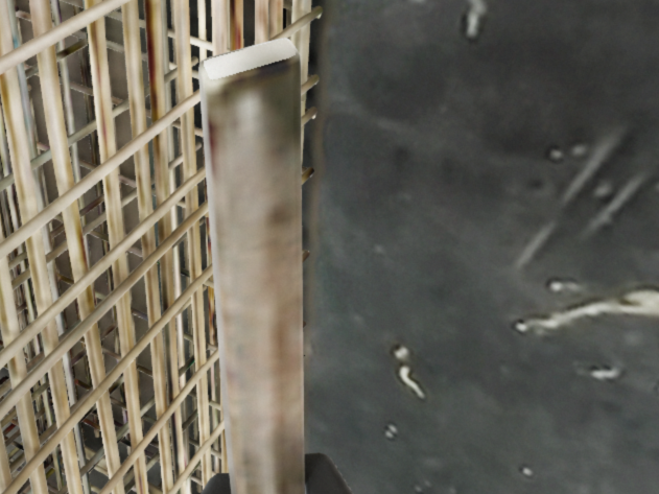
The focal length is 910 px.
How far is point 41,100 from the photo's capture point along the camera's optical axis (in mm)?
252

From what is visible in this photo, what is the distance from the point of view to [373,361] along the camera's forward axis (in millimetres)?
240

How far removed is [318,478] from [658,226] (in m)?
0.106

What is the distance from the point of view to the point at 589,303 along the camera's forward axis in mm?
197

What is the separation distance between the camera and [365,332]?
0.236m

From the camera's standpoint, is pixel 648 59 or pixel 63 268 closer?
pixel 648 59

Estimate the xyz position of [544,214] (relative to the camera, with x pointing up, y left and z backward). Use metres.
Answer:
(0.007, -0.044, -0.191)

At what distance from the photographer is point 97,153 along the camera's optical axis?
0.251 m

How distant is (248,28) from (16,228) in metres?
0.074

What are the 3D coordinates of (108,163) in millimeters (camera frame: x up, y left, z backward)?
(13, 33, -135)

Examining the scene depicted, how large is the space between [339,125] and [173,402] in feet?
0.233

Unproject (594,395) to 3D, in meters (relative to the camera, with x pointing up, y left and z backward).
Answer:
(-0.034, -0.060, -0.210)

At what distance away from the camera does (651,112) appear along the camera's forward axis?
0.553 ft

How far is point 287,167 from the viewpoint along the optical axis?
0.072m

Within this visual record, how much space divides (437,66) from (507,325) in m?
0.064

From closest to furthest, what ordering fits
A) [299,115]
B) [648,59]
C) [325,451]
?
[299,115]
[648,59]
[325,451]

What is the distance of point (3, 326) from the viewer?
127mm

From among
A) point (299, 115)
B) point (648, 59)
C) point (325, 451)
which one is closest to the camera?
point (299, 115)

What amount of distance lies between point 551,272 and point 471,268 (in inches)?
0.73

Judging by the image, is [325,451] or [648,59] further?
[325,451]

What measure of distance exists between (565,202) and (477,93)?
28 millimetres

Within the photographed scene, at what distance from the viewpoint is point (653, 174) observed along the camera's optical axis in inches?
6.88

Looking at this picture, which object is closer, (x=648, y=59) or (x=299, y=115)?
(x=299, y=115)
